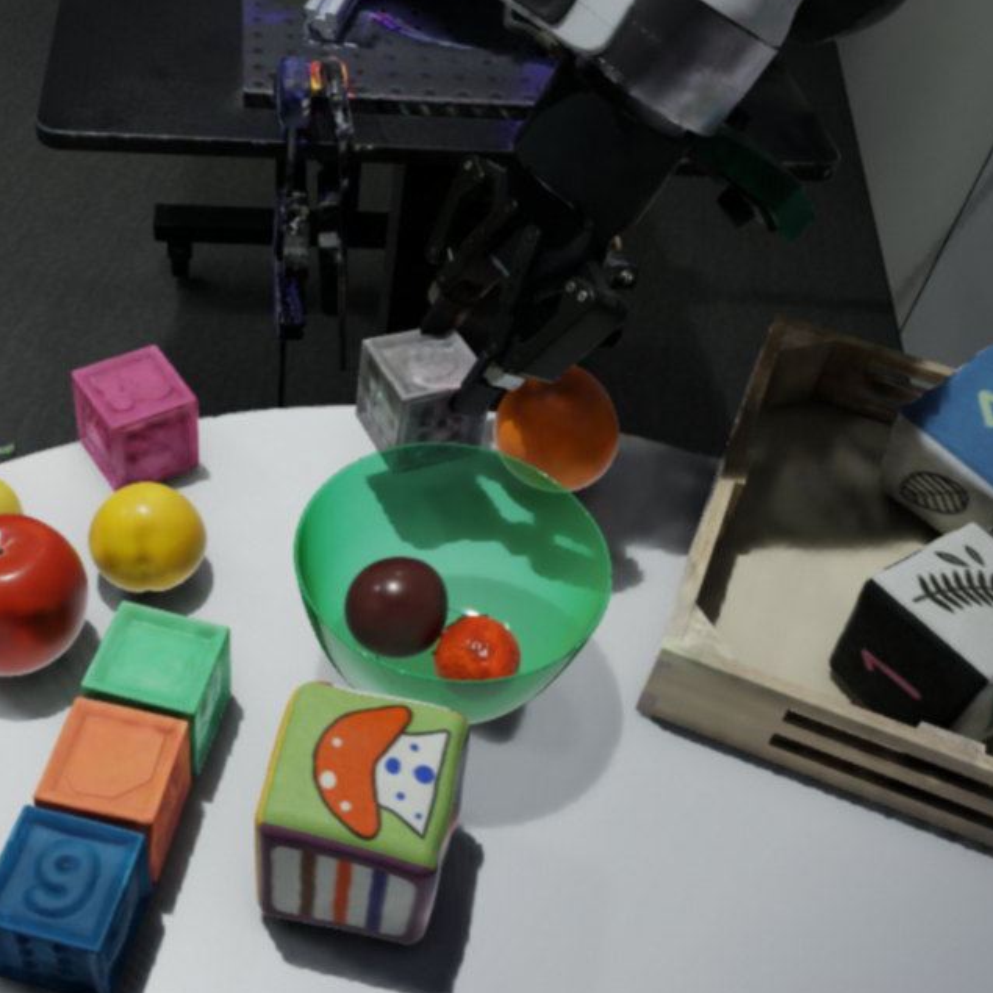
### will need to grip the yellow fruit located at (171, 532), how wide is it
5.9 centimeters

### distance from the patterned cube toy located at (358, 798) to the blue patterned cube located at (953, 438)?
40.6 centimeters

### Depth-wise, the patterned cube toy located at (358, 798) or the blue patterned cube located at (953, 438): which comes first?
The patterned cube toy

